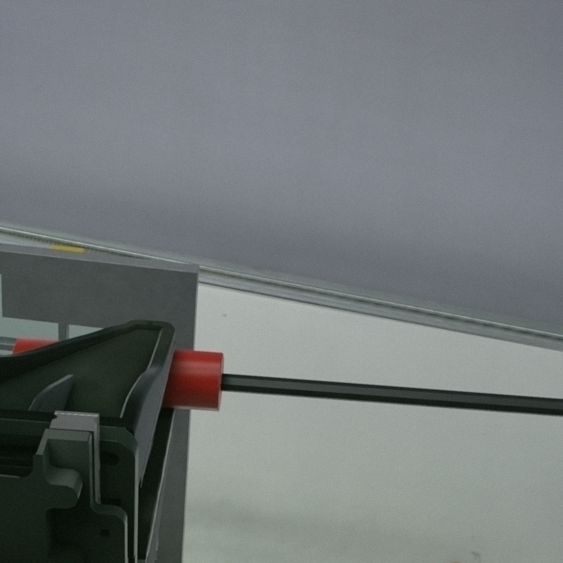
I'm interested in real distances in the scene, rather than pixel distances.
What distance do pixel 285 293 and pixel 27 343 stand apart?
53.9cm

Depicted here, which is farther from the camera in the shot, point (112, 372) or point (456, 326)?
point (456, 326)

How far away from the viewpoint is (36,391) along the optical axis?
341mm

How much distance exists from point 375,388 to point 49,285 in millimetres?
164

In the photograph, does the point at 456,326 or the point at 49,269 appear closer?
the point at 49,269

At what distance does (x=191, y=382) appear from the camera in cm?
36.9

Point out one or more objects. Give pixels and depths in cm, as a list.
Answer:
- red hook (190, 368): 37.0 cm

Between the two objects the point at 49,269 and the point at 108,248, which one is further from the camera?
the point at 108,248

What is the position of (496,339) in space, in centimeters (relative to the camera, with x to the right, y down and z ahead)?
(13.7, 3.7, 88.8)

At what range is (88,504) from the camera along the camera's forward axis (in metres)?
0.284

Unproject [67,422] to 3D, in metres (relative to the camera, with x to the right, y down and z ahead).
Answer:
(-0.043, 0.028, 0.282)

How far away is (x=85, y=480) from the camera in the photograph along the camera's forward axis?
0.281m

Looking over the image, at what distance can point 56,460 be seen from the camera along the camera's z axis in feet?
0.916

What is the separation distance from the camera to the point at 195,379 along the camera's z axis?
1.211 ft

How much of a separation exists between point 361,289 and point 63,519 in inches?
25.14

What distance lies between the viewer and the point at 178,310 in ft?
1.624

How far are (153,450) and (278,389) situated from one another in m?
0.037

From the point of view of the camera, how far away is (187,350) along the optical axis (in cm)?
37.6
